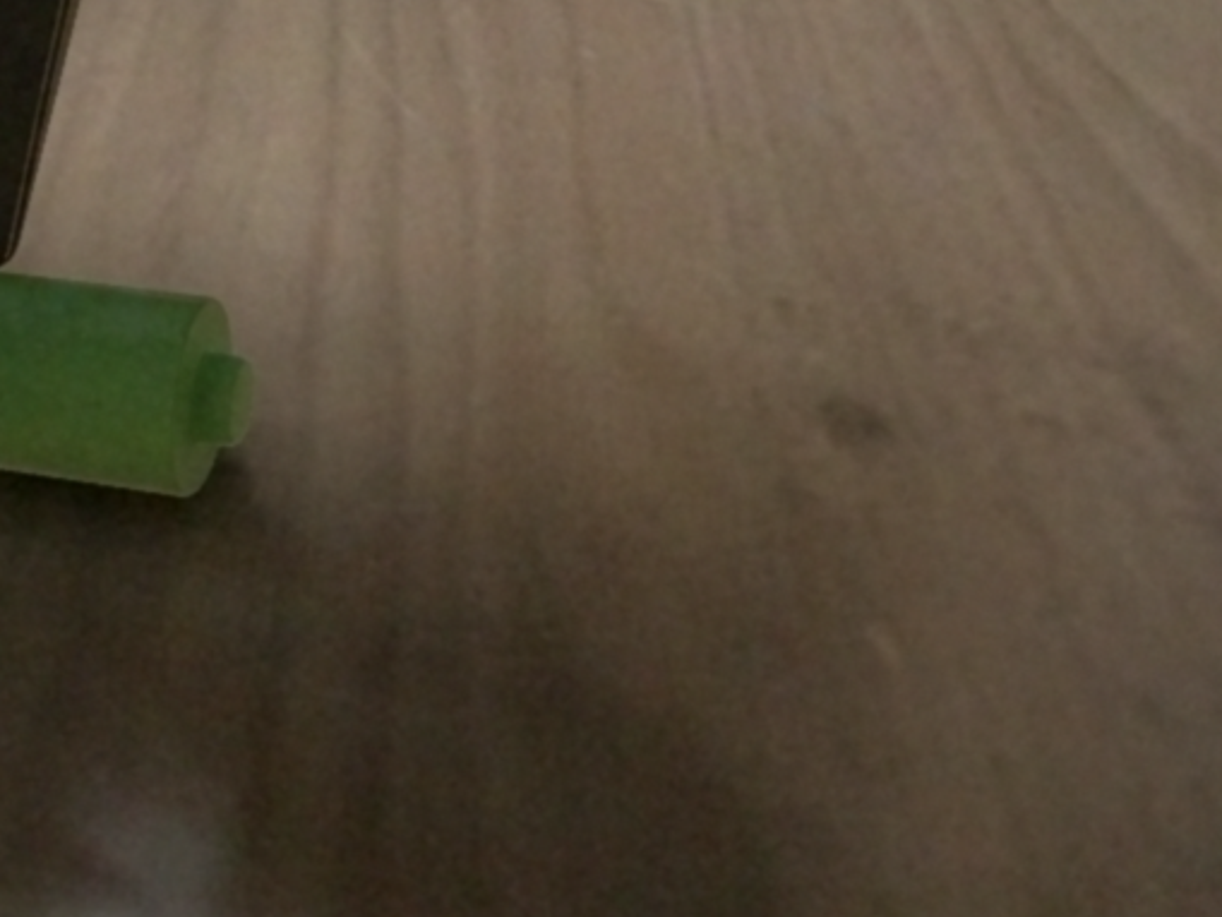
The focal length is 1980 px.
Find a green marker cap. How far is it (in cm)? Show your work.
Position in the image: (54, 370)
Edges: (53, 477), (81, 281)
Size in the image = √((81 - 53)² + (477 - 281)²) = 198 px
Real size ≈ 1.6 cm
Depth = focal length · real size / size in the image = 1980 · 1.6 / 198 = 16.0 cm
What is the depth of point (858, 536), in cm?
16.0
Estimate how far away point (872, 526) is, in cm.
16.1
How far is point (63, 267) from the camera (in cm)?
19.4
